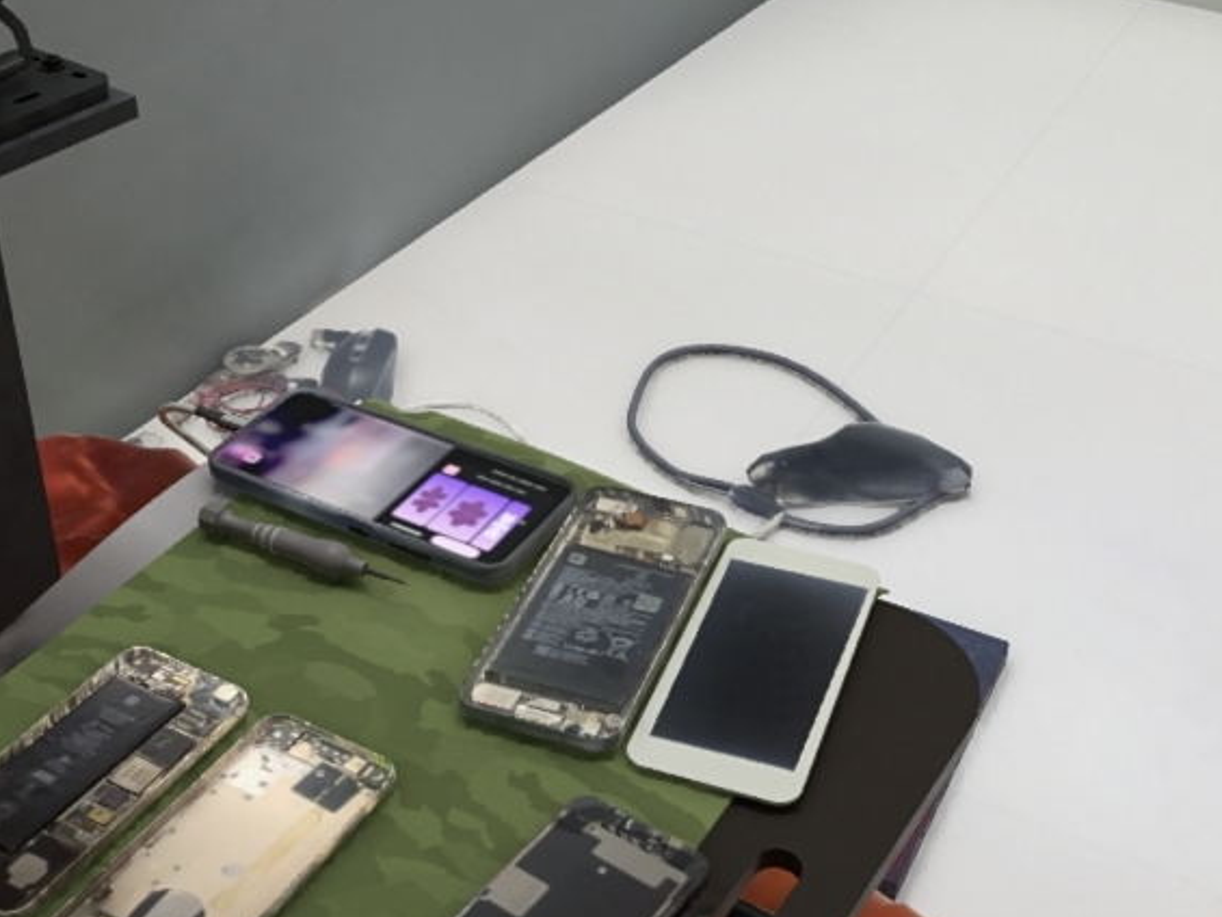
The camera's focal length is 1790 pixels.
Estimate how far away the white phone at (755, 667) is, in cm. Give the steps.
True size ≈ 7.4 cm
Edges: (681, 640), (836, 698)
Size in pixels = √((836 − 681)² + (698 − 640)²) = 165 px
Distance = focal length × true size ÷ size in pixels = 1790 × 7.4 ÷ 165 = 80.3 cm
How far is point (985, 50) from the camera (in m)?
2.189
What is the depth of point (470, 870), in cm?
67.8
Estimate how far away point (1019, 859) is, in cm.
110.7
